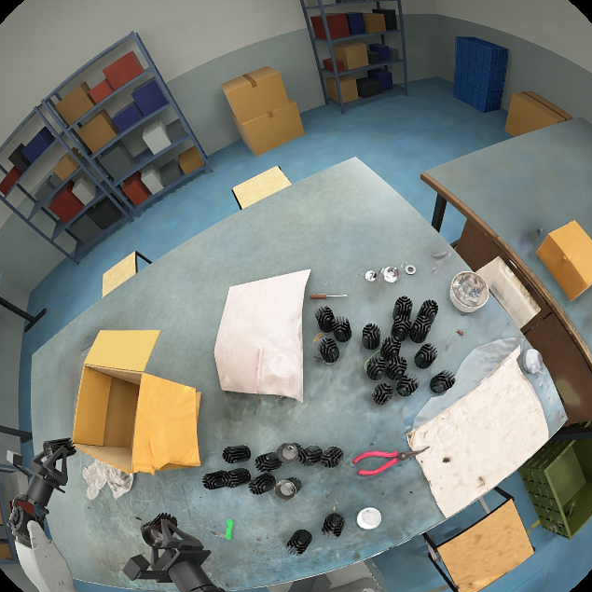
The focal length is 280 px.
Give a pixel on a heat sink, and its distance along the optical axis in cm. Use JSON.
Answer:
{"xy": [342, 329], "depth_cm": 66.5}

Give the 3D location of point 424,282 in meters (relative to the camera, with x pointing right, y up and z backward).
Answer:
(0.368, 0.037, -0.736)

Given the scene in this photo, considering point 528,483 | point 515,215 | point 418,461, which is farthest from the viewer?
point 528,483

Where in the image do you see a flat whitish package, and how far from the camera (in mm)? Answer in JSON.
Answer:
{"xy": [270, 328], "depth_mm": 703}

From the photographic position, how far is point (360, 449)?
22.92 inches

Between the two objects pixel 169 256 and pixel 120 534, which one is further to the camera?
pixel 169 256

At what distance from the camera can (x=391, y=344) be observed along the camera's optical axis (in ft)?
2.002

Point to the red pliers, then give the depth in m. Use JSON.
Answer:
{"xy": [407, 454], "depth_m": 0.537}

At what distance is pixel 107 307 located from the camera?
1021 mm

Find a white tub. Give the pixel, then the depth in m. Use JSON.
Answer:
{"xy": [473, 288], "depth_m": 0.638}

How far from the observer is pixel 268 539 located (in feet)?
1.681

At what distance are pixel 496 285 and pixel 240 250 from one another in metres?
0.851

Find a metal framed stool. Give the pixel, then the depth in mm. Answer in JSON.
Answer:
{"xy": [486, 544], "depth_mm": 501}

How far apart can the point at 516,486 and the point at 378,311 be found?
1419 millimetres

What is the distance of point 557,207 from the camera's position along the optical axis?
0.715 meters

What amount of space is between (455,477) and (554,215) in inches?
38.90

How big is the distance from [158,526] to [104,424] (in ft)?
1.413

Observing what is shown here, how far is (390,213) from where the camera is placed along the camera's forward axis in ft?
2.873

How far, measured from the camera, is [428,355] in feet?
1.906

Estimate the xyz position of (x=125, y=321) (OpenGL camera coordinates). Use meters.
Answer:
(-0.675, -0.099, -0.953)

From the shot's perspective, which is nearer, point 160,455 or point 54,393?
point 160,455

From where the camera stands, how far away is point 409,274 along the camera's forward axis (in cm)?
75.5

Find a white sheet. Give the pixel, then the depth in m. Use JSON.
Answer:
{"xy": [496, 429], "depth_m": 0.500}
